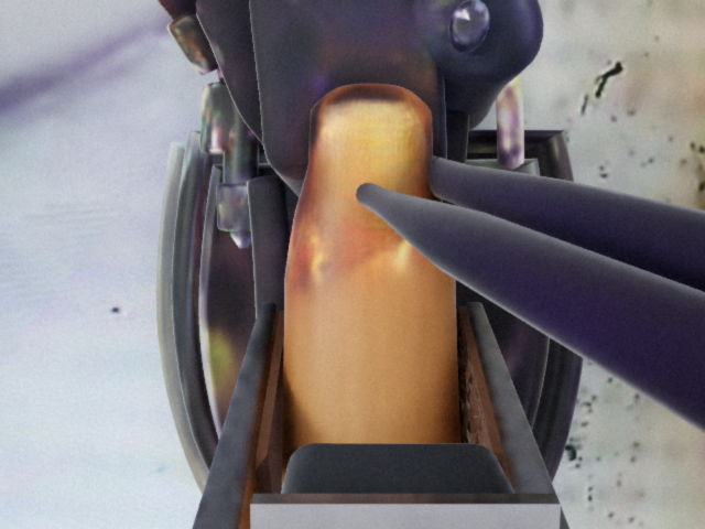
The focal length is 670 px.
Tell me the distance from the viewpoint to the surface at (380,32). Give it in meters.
Looks like 0.151m.

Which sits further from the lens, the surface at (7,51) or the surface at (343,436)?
the surface at (7,51)

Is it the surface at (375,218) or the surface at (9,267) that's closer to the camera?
The surface at (375,218) sits closer.

